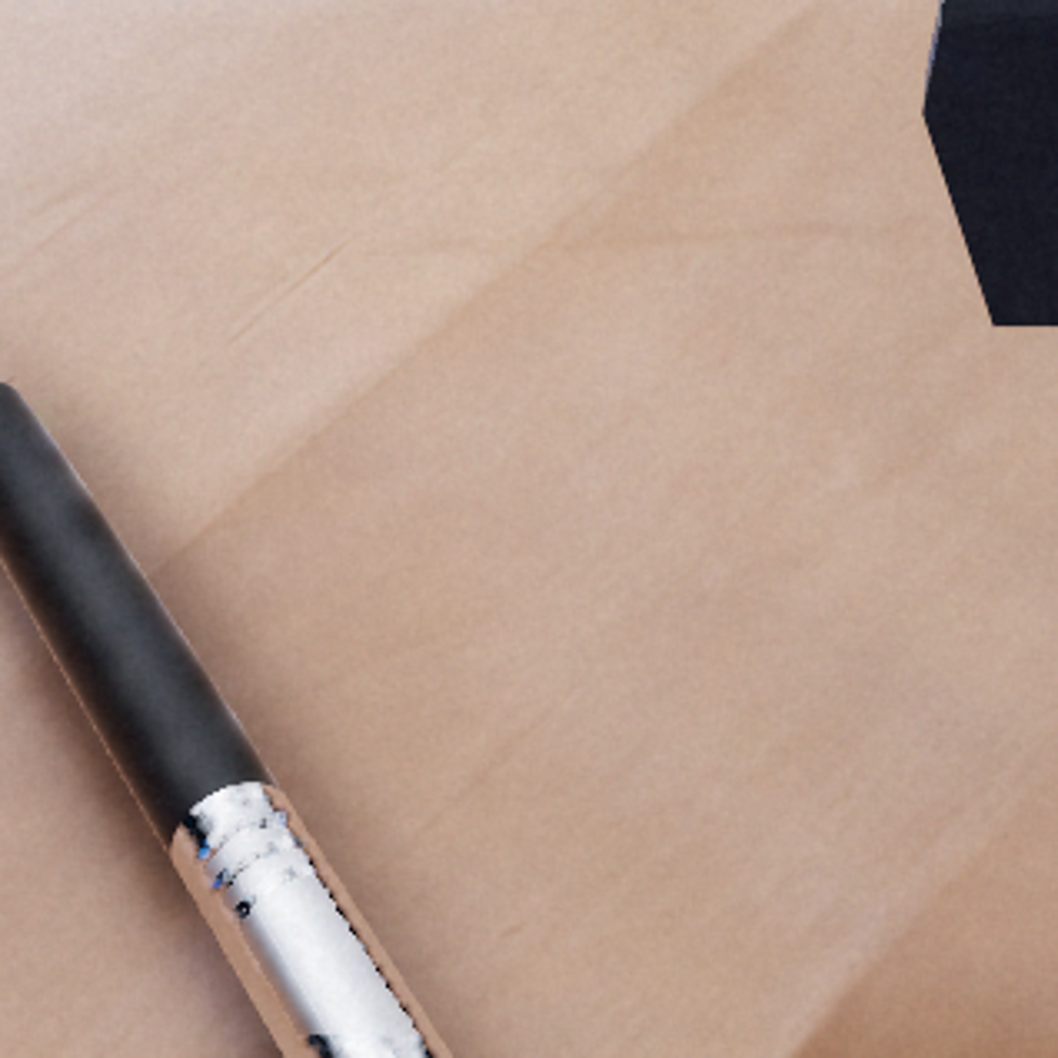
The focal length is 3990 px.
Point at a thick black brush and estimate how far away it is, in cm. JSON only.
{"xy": [151, 733], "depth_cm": 39.7}
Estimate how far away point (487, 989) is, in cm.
39.1
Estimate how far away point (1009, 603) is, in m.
0.429
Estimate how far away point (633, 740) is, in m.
0.414
